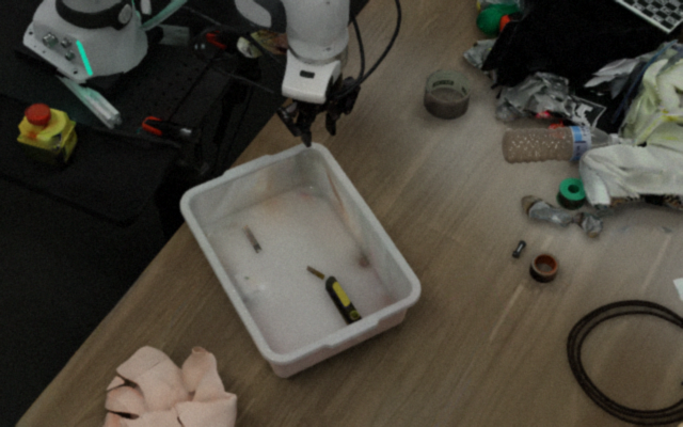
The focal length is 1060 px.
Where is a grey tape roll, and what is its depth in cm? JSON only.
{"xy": [443, 112], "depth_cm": 193.0}
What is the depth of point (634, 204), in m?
1.840
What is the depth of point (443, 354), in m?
1.663
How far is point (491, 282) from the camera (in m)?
1.743
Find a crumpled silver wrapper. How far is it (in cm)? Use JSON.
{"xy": [540, 92], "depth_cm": 192.7}
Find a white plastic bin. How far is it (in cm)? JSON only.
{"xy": [265, 287], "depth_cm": 172.7}
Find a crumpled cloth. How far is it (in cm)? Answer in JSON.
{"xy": [665, 107], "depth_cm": 179.2}
